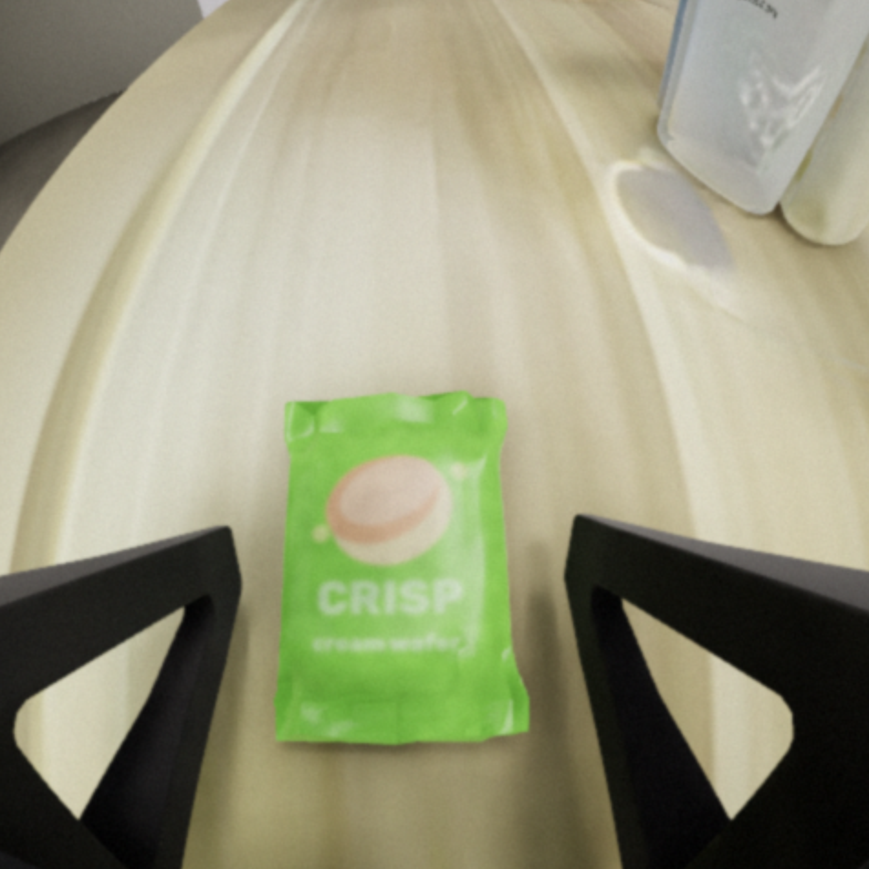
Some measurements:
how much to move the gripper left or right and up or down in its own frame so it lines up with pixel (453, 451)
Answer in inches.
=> Move the gripper 0.4 in right and 0.5 in up.
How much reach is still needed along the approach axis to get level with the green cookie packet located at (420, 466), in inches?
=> 0.5 in along the approach axis.
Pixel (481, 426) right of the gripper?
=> yes
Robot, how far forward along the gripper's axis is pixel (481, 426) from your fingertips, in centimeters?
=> Around 2.8 cm forward.
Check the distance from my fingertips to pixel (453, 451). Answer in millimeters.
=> About 24 mm straight-line.
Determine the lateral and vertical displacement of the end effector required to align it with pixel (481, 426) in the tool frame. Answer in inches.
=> The sideways and vertical offset from the gripper's axis to pixel (481, 426) is 0.7 in right and 0.6 in up.
